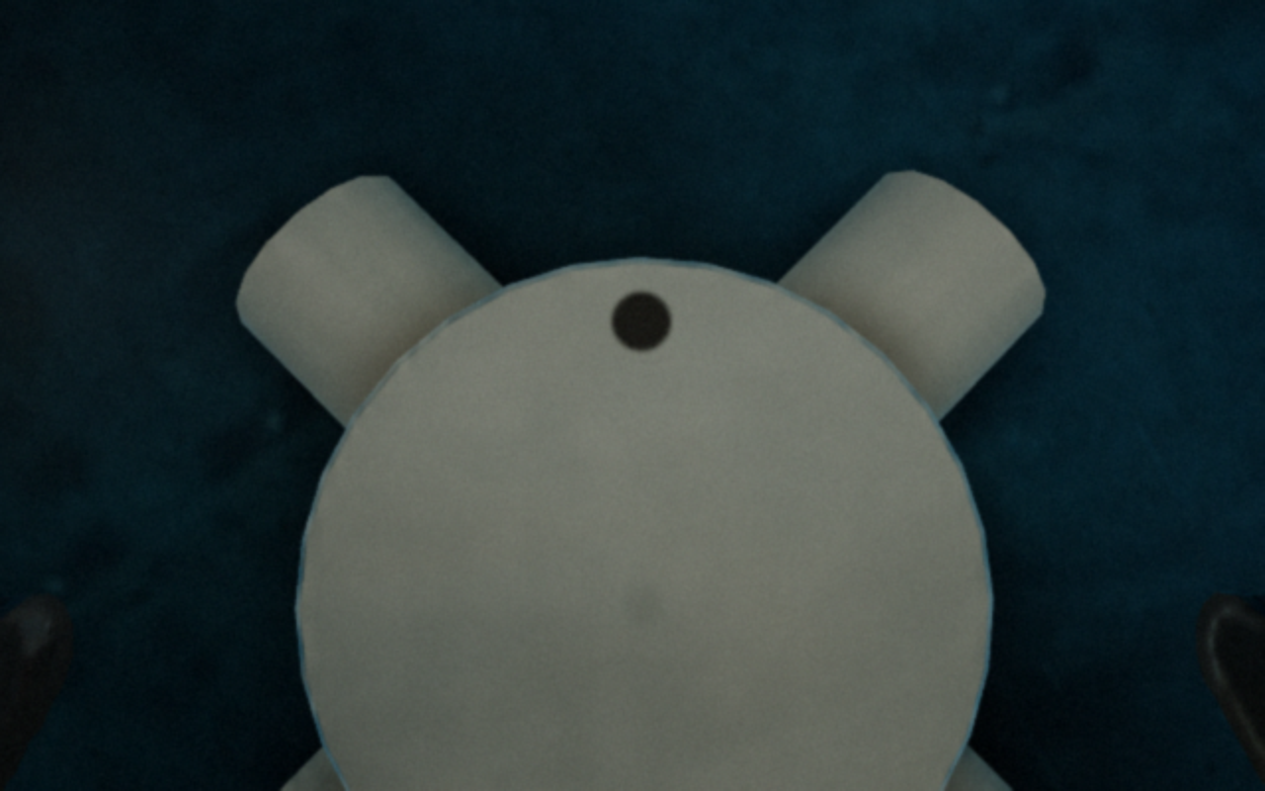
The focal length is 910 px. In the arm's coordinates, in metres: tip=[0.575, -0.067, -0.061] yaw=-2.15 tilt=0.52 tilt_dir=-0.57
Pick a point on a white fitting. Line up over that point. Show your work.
White fitting: at (487, 588)
Where the gripper would land: (635, 542)
Gap right in the image ≈ -0.014 m
Gap up in the image ≈ -0.004 m
Image right, in the arm's axes = (cos(yaw), sin(yaw)) = (cos(-2.15), sin(-2.15)) = (-0.547, -0.837)
Image up, in the arm's axes = (-sin(yaw), cos(yaw)) = (0.837, -0.547)
Move = gap right · image right + gap up · image up = -0.014 · (-0.547, -0.837) + (-0.004) · (0.837, -0.547) = (0.004, 0.014) m
New position = tip + move = (0.575, -0.067) + (0.004, 0.014) = (0.579, -0.053) m
Length of the move = √(0.004² + 0.014²) = 0.015 m
Already lined up (within 0.02 m)? 0.015 < 0.02, so yes
